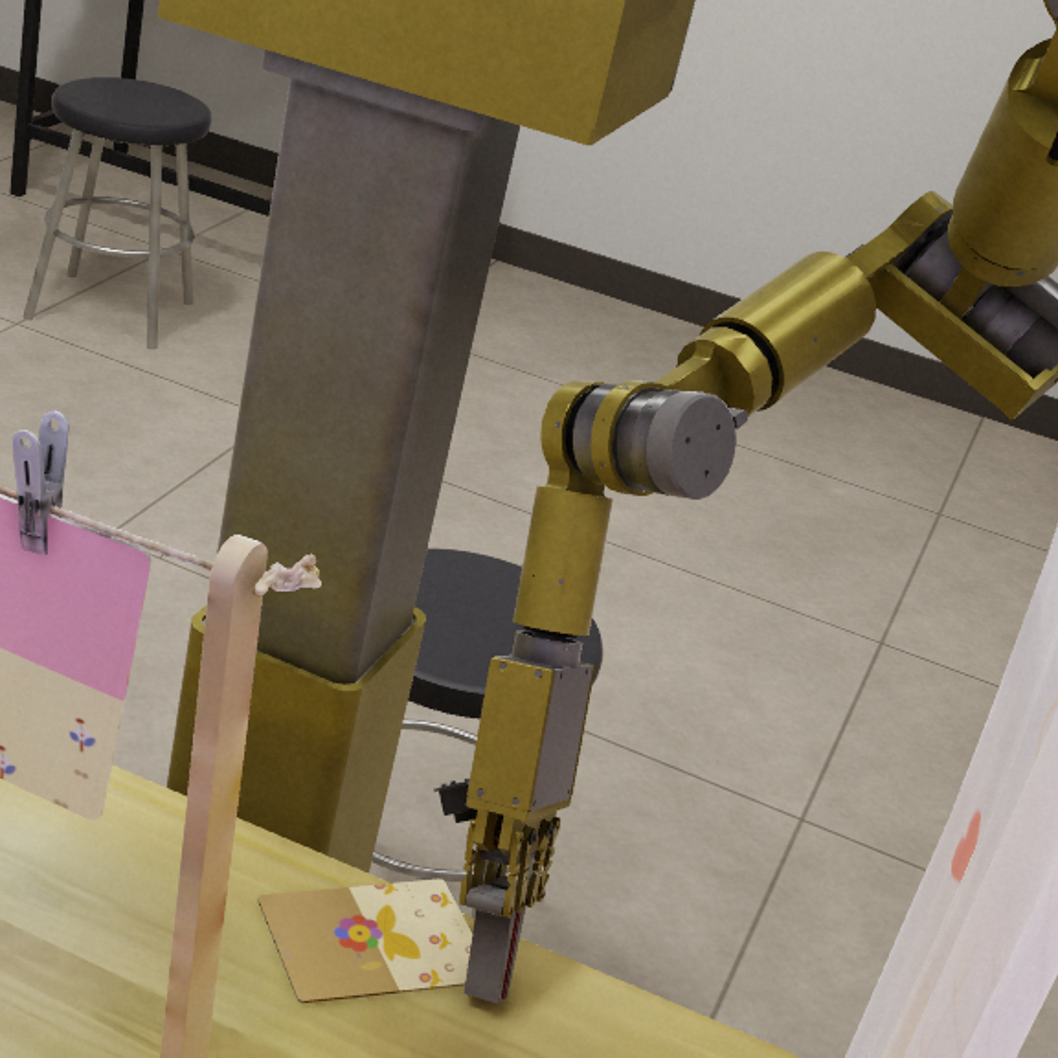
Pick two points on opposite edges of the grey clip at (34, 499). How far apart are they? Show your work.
Actual span ≈ 5.3 cm
Edge pixels: (30, 550), (42, 417)
Span in the image = √((42 − 30)² + (550 − 417)²) = 134 px
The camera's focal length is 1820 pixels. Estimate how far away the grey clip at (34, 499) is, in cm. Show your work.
Depth = focal length × actual span ÷ span in the image = 1820 × 5.3 ÷ 134 = 72.0 cm
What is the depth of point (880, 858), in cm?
260.0
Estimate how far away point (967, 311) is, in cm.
119.9
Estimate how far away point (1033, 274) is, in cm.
113.4
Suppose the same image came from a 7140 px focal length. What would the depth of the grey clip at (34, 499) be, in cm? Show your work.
Depth = focal length × actual span ÷ span in the image = 7140 × 5.3 ÷ 134 = 282.4 cm
